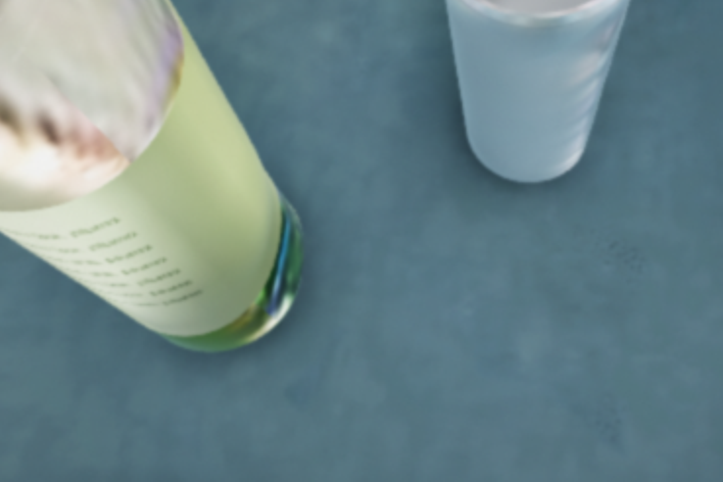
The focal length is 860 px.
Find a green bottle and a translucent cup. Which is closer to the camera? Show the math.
Green bottle: at (149, 204), depth ≈ 18.3 cm
Translucent cup: at (524, 95), depth ≈ 25.1 cm
Comparison: 18.3 < 25.1
Closer: green bottle
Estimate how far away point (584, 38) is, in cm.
22.6
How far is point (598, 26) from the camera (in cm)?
22.5
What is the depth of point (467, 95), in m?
0.277
